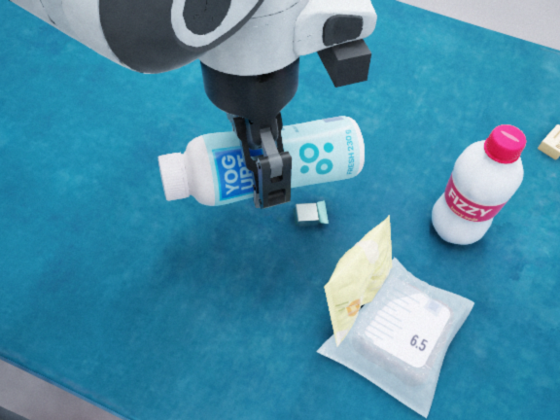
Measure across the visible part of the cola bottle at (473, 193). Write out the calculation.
Physical span ≈ 5.6 cm
Opposite edges: (448, 181), (501, 208)
Span in pixels = √((501 − 448)² + (208 − 181)²) = 59 px
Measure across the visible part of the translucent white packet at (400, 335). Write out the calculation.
Physical span ≈ 10.9 cm
Opposite edges: (372, 382), (431, 285)
Span in pixels = √((431 − 372)² + (382 − 285)²) = 114 px
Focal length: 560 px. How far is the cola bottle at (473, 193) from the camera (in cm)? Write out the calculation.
Distance from the camera = focal length × physical span ÷ span in pixels = 560 × 5.6 ÷ 59 = 53.2 cm
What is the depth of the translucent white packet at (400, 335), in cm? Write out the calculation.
Distance from the camera = focal length × physical span ÷ span in pixels = 560 × 10.9 ÷ 114 = 53.5 cm
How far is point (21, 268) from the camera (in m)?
0.574
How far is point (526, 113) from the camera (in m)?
0.722
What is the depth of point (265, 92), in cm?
40.9
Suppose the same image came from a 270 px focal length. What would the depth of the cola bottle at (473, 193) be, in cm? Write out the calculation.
Distance from the camera = focal length × physical span ÷ span in pixels = 270 × 5.6 ÷ 59 = 25.6 cm
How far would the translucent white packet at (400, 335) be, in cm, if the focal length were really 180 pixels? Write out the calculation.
Distance from the camera = focal length × physical span ÷ span in pixels = 180 × 10.9 ÷ 114 = 17.2 cm
